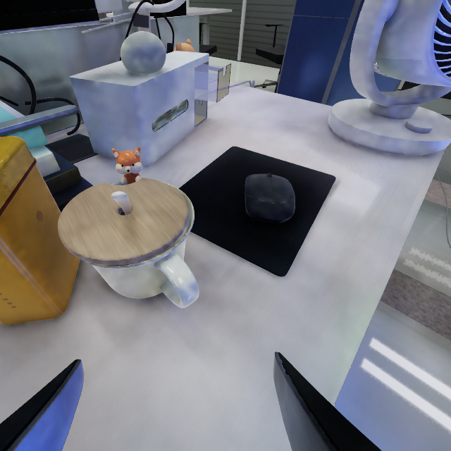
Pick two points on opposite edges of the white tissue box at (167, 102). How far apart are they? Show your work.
True span: about 26.8 cm
Edges: (86, 128), (229, 84)
Span in the image = sqrt((229 - 86)^2 + (128 - 84)^2) = 150 px
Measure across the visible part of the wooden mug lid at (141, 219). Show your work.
True span: about 9.7 cm
Edges: (57, 229), (188, 215)
Span in the image = sqrt((188 - 57)^2 + (229 - 215)^2) = 132 px
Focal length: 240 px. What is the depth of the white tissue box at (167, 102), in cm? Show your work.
Distance from the camera = focal length * true span / span in the image = 240 * 26.8 / 150 = 42.9 cm
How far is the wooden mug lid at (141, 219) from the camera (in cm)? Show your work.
Distance from the camera = focal length * true span / span in the image = 240 * 9.7 / 132 = 17.6 cm
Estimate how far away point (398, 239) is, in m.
0.279
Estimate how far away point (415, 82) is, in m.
0.379
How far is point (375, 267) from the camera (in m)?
0.251
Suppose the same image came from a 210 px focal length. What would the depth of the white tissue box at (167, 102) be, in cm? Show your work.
Distance from the camera = focal length * true span / span in the image = 210 * 26.8 / 150 = 37.5 cm
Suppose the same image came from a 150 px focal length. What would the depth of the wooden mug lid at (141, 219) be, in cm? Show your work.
Distance from the camera = focal length * true span / span in the image = 150 * 9.7 / 132 = 11.0 cm
